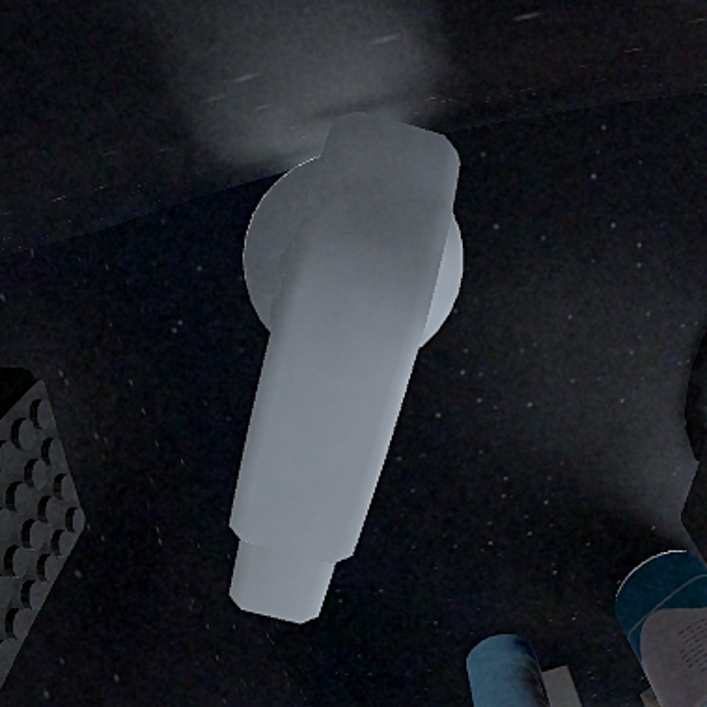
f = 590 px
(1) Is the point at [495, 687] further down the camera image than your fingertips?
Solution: Yes.
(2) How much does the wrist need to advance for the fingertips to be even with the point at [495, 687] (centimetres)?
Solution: Approximately 12.3 centimetres.
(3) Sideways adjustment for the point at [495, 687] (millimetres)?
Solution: It's 70 millimetres to the right.
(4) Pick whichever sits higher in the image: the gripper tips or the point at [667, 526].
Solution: The gripper tips are higher in the image.
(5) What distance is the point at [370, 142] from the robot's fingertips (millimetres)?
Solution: 41 millimetres.
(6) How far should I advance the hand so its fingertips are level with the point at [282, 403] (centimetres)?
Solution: It's 1.1 centimetres.
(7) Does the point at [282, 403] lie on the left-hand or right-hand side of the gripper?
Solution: Easy: left.
